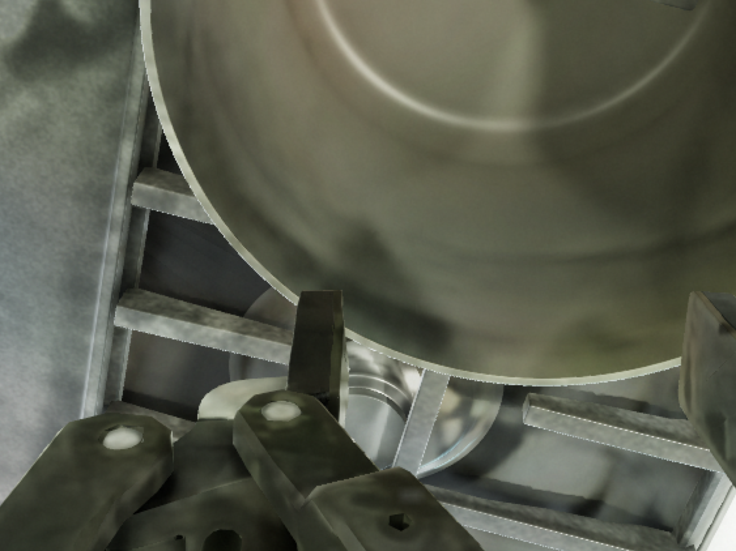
Input: Estimate the distance from the fingertips to pixel (100, 34).
A) 215 millimeters
B) 367 millimeters
C) 126 millimeters
Output: A
Input: Pixel (605, 372) left of the gripper?
A) No
B) Yes
Output: A
Input: Robot self-check: advance 30 millimeters in gripper direction; still short of pixel (605, 372)?
A) No
B) Yes
Output: B
